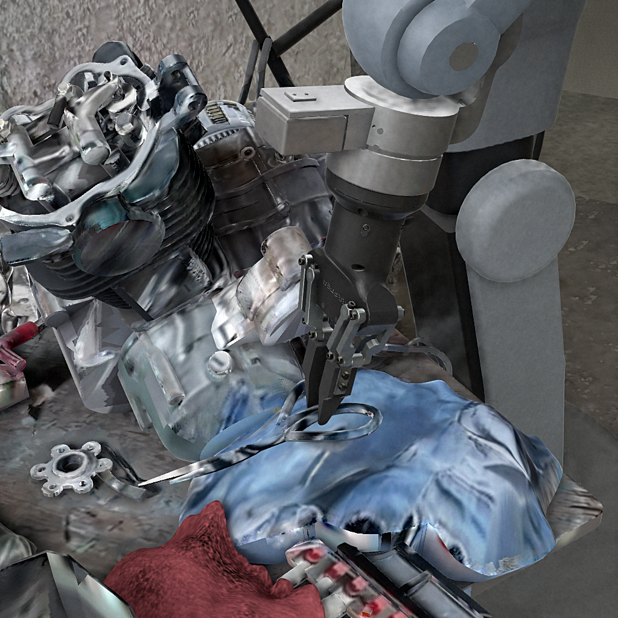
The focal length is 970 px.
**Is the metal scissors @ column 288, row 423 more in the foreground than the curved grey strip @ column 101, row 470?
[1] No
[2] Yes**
[2]

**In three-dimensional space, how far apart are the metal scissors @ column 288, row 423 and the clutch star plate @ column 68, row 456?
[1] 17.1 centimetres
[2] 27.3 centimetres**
[2]

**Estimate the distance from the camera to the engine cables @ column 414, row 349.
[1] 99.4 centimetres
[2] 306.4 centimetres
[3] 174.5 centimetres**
[1]

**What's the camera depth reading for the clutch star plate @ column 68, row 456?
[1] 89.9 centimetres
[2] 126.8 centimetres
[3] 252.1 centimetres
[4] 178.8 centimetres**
[1]

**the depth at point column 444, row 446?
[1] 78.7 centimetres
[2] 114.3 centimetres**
[1]

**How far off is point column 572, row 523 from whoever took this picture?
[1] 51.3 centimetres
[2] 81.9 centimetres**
[2]

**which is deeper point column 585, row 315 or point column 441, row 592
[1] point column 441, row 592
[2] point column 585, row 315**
[2]

